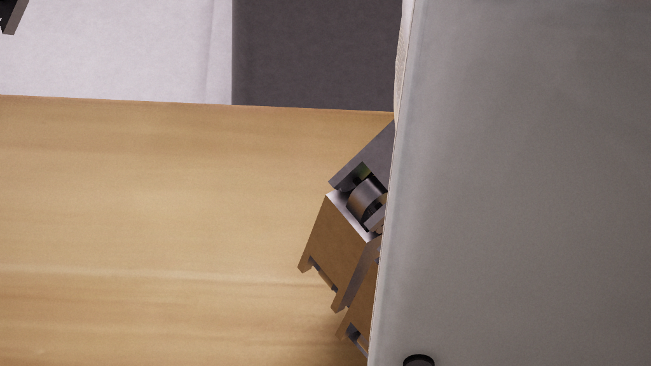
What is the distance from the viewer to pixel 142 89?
1292mm

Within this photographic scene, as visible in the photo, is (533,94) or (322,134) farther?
(322,134)

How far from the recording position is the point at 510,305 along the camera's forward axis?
52.6 centimetres

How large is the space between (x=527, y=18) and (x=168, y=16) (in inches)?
35.36

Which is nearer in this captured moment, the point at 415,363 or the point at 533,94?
the point at 533,94

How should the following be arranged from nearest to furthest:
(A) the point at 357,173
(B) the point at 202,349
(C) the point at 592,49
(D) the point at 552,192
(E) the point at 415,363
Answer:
(C) the point at 592,49 < (D) the point at 552,192 < (E) the point at 415,363 < (A) the point at 357,173 < (B) the point at 202,349

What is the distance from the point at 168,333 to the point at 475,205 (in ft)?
1.102

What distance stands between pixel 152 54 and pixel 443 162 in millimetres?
841

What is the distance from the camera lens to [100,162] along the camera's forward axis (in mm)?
879

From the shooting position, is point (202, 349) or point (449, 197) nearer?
point (449, 197)

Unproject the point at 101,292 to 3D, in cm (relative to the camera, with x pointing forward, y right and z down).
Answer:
(82.9, -9.2, 4.5)

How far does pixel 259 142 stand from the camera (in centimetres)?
89.1

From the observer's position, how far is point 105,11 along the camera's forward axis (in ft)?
4.400

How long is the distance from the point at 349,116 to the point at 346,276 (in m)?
0.155

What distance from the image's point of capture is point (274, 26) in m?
1.198

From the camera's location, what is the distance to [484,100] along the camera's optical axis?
47.5 centimetres

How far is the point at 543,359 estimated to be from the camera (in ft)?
1.776

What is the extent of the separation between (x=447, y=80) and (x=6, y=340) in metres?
0.384

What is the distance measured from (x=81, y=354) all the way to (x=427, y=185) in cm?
34.1

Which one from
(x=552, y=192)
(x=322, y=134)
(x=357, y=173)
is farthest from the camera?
(x=322, y=134)

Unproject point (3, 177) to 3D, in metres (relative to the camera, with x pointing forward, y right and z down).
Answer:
(0.871, -0.138, -0.002)

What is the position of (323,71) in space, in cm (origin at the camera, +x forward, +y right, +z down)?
(122.3, -0.1, -6.7)

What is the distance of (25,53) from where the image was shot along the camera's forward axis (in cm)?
131.1
